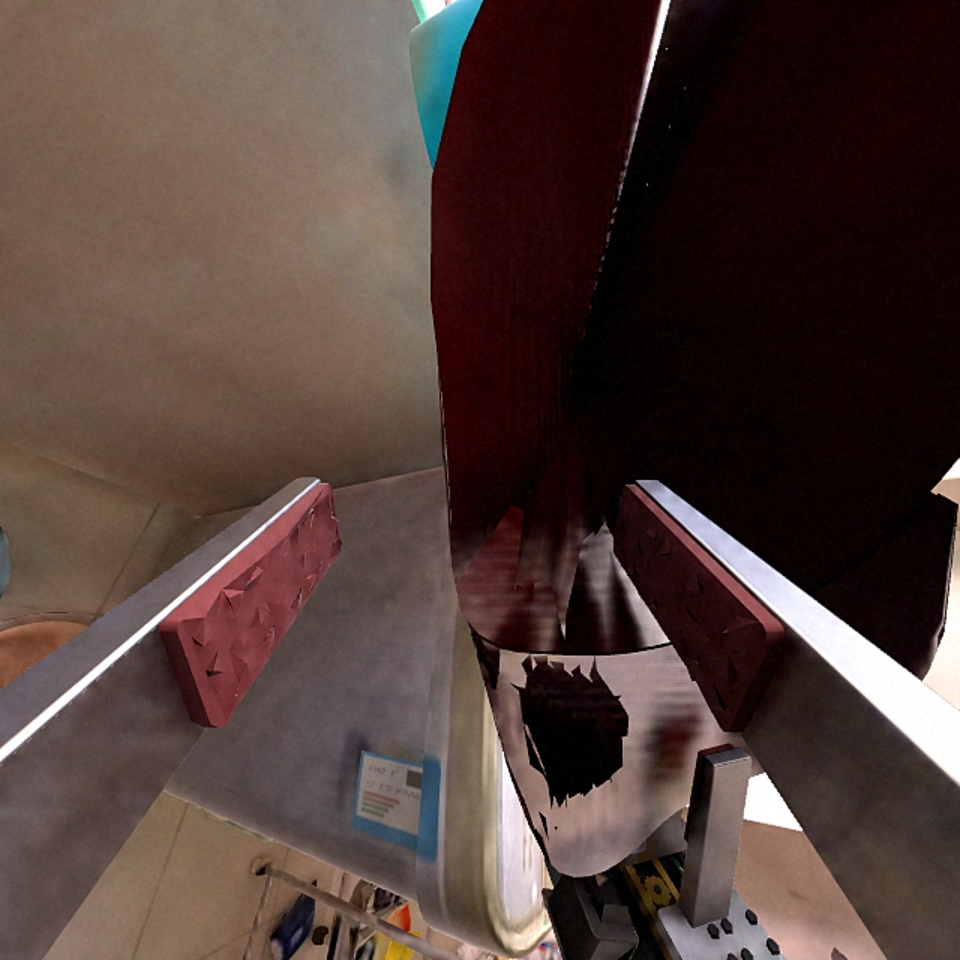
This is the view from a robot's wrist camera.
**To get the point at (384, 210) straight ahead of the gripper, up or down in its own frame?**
up

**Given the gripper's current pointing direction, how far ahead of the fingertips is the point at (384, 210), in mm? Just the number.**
259

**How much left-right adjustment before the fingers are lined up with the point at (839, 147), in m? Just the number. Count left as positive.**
-0.080

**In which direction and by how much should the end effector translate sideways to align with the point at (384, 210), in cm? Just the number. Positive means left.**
+7.4

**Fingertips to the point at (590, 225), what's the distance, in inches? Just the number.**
3.0

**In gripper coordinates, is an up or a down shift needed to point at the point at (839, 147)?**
up

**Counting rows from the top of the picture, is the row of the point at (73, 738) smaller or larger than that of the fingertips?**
larger

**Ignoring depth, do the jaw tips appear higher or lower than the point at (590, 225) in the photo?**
lower

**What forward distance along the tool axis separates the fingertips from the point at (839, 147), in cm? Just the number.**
3.3

